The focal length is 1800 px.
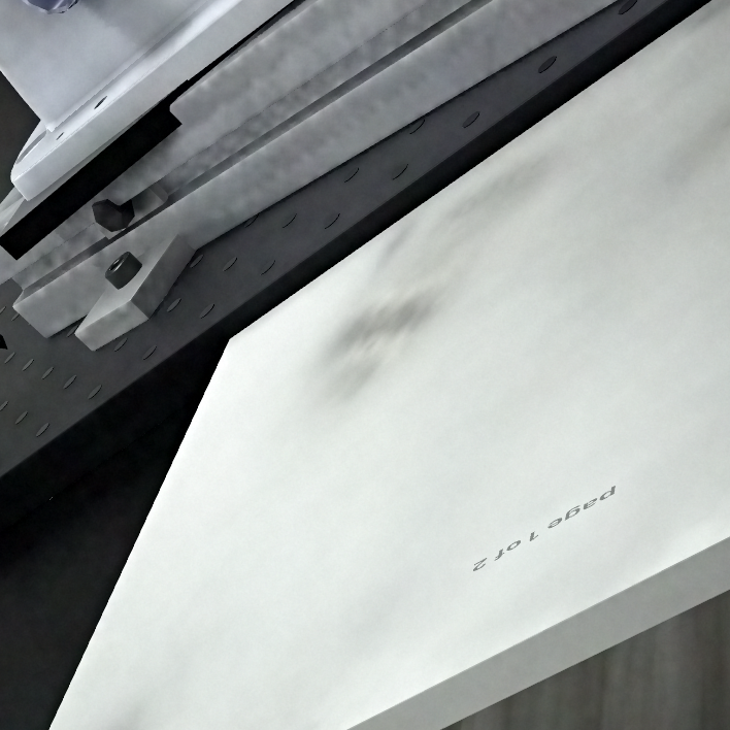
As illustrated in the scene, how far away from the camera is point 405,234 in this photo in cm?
45.6

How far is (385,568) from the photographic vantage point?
0.322 metres

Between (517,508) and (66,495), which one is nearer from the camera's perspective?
(517,508)

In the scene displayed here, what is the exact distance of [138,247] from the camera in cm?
59.1

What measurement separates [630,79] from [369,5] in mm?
90

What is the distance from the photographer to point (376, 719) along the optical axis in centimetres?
28.6

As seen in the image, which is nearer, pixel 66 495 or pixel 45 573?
pixel 45 573

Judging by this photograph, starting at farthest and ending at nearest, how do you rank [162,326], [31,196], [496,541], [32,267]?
1. [32,267]
2. [31,196]
3. [162,326]
4. [496,541]

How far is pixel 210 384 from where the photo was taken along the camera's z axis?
19.09 inches

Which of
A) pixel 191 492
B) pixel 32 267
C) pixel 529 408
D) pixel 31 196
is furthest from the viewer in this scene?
pixel 32 267

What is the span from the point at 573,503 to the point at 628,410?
20 millimetres

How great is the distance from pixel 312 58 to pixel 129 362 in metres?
0.109

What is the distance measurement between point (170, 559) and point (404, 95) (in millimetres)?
157

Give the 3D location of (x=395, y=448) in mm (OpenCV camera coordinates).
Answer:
(6, 17, 359)

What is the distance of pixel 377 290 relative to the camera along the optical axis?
440 millimetres

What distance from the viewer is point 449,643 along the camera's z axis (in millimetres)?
285

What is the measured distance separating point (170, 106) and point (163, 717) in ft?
0.791

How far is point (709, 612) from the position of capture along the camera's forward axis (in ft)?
5.325

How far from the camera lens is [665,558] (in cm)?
25.7

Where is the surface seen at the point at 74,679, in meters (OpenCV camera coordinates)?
(-0.064, 0.070, 0.395)

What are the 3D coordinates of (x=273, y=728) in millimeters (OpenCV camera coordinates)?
(-16, 63, 308)

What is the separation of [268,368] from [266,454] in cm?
5.0

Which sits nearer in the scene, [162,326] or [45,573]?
[45,573]
